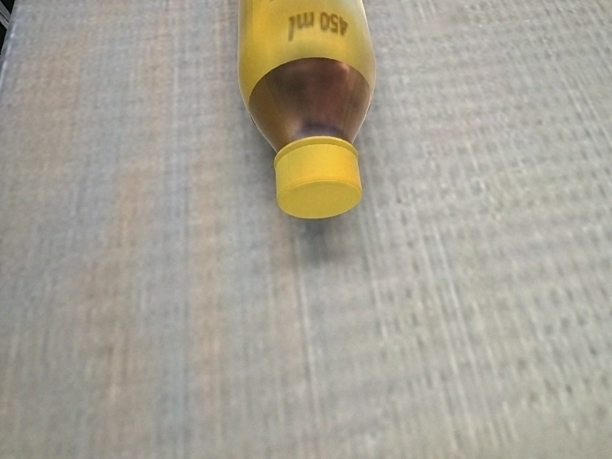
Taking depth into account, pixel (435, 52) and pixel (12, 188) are 237 millimetres apart.
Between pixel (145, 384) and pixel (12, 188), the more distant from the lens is pixel (12, 188).
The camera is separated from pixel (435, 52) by 206 millimetres.
